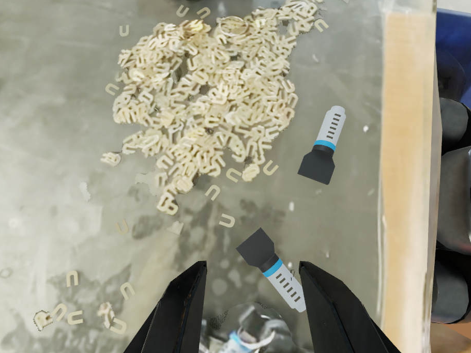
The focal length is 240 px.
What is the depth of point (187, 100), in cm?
19.4
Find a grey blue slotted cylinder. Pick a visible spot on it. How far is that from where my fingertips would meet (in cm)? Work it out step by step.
Where the fingertips would meet: pixel (253, 266), depth ≈ 9.5 cm
Grey blue slotted cylinder: pixel (316, 166), depth ≈ 17.6 cm
Ahead = object depth - fingertip depth = 17.6 - 9.5 = 8.1 cm
Right of the fingertips ≈ 5.1 cm
Down from the fingertips ≈ -4.3 cm
Straight-line distance = sqrt(ahead^2 + right^2 + down^2) = sqrt(8.1^2 + 5.1^2 + (-4.3)^2) = 10.5 cm
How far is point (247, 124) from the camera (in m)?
0.187
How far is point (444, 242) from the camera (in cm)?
29.9
